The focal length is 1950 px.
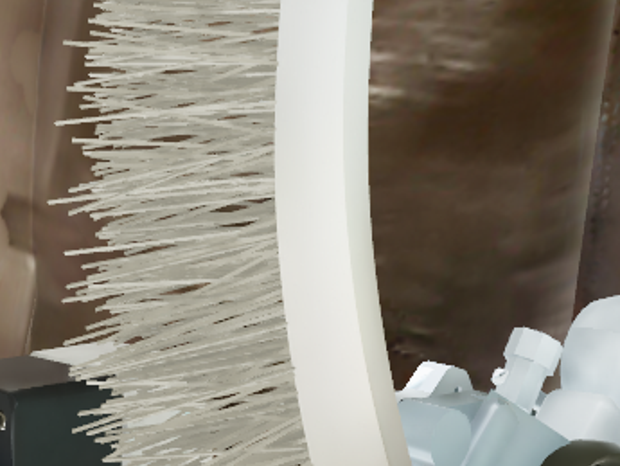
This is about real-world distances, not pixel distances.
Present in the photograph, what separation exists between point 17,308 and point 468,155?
4.91 inches

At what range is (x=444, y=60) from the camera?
46.8 centimetres

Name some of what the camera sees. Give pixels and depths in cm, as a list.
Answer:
- brush (322, 195): 22.9 cm

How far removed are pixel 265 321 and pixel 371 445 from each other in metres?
0.025

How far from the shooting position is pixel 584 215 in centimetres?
51.5

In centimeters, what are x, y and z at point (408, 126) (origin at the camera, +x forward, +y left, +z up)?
(46.9, -2.4, 2.5)

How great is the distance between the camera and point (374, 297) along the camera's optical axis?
23.0cm

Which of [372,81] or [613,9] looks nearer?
[372,81]

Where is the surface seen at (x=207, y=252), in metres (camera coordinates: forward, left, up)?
(0.236, 0.012, -0.002)

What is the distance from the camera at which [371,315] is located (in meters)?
0.227

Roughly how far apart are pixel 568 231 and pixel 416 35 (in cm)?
7.7

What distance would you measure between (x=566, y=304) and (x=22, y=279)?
0.468ft

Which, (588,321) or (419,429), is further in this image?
(588,321)

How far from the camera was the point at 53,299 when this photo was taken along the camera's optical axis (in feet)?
1.636

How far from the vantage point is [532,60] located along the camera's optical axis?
1.575 feet

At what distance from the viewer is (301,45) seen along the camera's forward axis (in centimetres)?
23.4

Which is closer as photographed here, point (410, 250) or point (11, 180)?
point (410, 250)

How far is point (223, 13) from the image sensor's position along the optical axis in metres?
0.242
